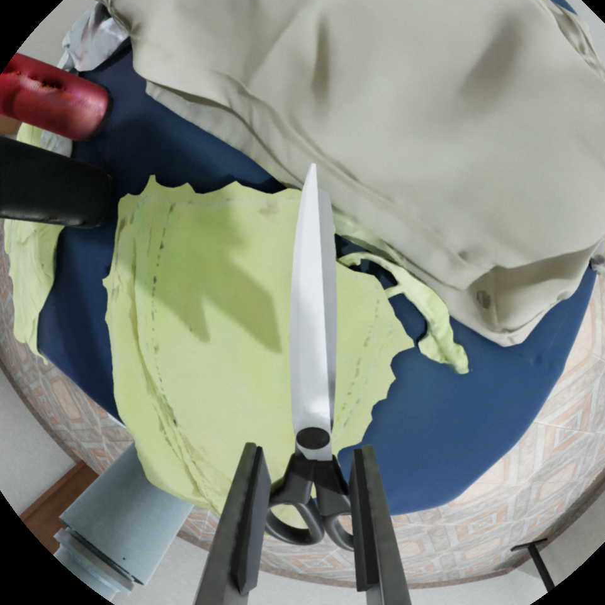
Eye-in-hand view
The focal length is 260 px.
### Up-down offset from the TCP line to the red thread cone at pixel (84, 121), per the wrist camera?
Up: 7.4 inches.

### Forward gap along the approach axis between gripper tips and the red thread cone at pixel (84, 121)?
Around 4.0 inches.

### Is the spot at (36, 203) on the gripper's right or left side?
Left.

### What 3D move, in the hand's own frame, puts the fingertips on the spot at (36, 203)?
Left: 6.6 inches / up: 4.6 inches / forward: 1.4 inches.

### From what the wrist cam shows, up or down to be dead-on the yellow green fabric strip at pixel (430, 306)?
Up.

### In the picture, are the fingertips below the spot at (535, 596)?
No.

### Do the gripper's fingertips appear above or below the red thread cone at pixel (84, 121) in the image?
Below.

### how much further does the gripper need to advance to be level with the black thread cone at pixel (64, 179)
Around 2.3 inches.

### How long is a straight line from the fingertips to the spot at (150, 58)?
Around 8.4 inches.

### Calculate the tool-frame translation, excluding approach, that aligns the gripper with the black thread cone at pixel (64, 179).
Left: 6.3 inches / up: 5.1 inches.

